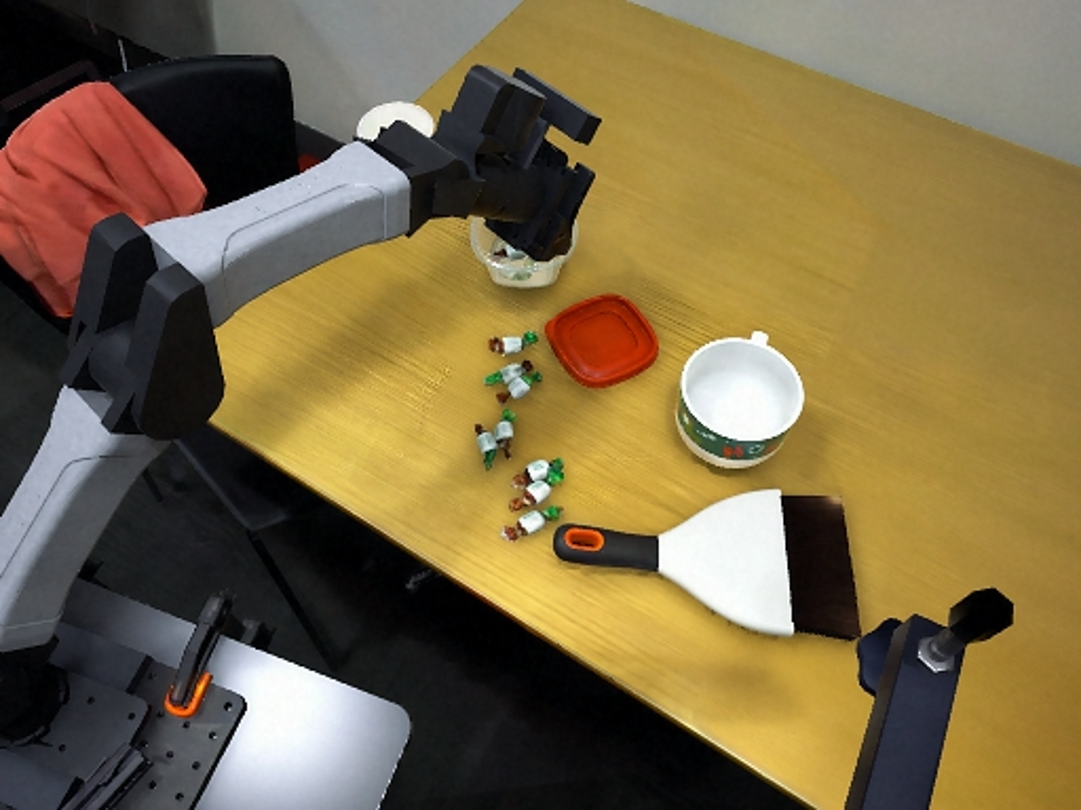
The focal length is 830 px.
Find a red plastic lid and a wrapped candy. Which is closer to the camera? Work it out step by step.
Red plastic lid: pixel (609, 346), depth ~ 94.6 cm
Wrapped candy: pixel (526, 524), depth ~ 82.4 cm
Depths: 82.4 < 94.6
Closer to the camera: wrapped candy
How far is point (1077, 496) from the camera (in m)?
0.854
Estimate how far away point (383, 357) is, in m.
0.948
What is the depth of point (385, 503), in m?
0.854
